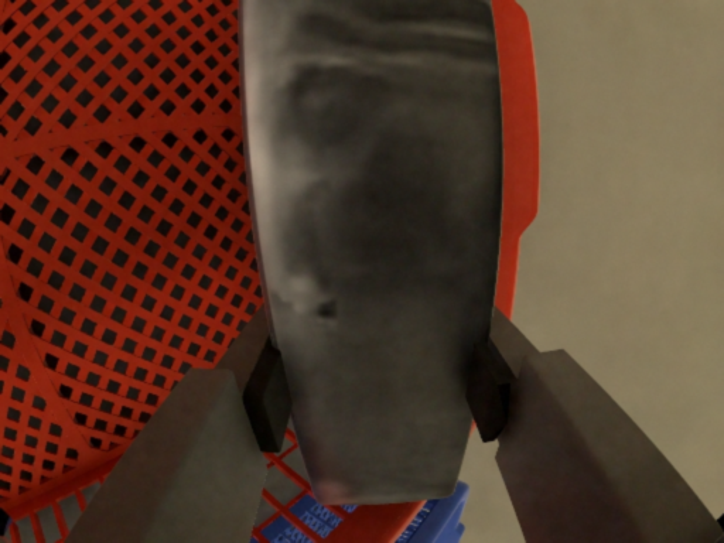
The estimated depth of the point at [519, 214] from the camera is 117 mm.
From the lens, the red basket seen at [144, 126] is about 82 mm away.
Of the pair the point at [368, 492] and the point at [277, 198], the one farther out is the point at [368, 492].
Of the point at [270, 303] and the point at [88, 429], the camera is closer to the point at [270, 303].
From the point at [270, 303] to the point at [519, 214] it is 107 mm.
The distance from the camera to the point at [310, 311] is 47 mm.
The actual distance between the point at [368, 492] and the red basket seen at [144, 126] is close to 126 mm.
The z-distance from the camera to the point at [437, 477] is 63 mm.
